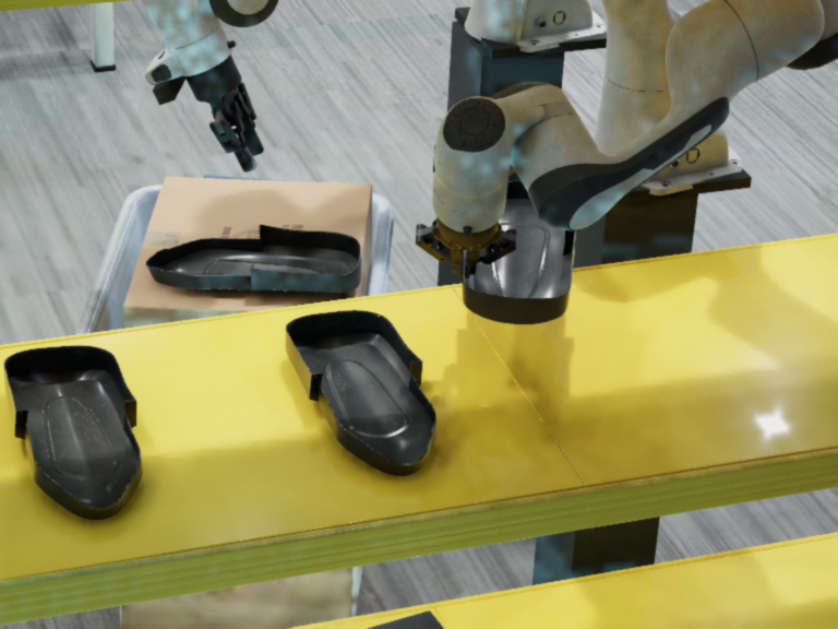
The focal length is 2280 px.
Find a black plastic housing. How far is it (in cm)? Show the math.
Location: (69, 395)
Edges: (20, 438), (130, 428)
Size in the image = √((130 − 20)² + (438 − 428)²) = 110 px
Real size ≈ 12.8 cm
Depth = focal length × real size / size in the image = 2280 × 12.8 / 110 = 265.3 cm
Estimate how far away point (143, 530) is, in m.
2.560
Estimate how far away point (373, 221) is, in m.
3.790
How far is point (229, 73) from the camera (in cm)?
331.6
